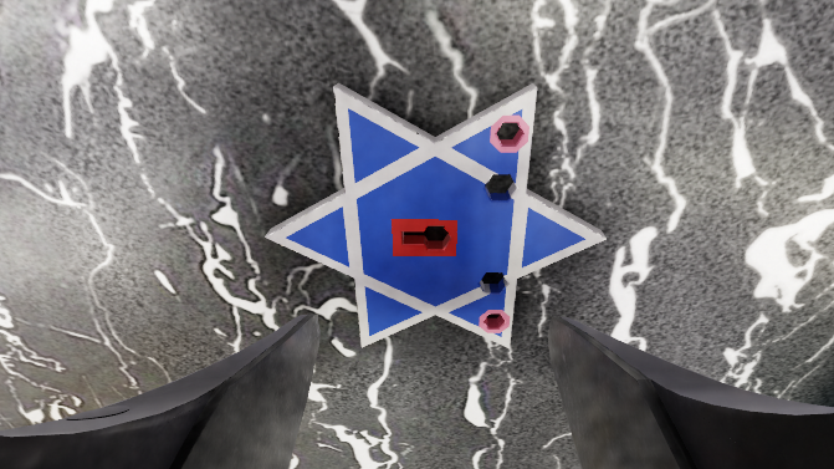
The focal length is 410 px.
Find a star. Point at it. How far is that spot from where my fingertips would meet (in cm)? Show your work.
Where the fingertips would meet: pixel (428, 308), depth ≈ 13.9 cm
Star: pixel (382, 189), depth ≈ 12.5 cm
Forward = object depth - fingertip depth = 12.5 - 13.9 = -1.4 cm
Right of the fingertips ≈ -1.4 cm
Down from the fingertips ≈ -4.0 cm
Straight-line distance = √(forward² + right² + down²) = √((-1.4)² + (-1.4)² + (-4.0)²) = 4.5 cm
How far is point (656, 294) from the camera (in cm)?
15.0
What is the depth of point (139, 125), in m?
0.124
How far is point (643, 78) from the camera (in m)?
0.117
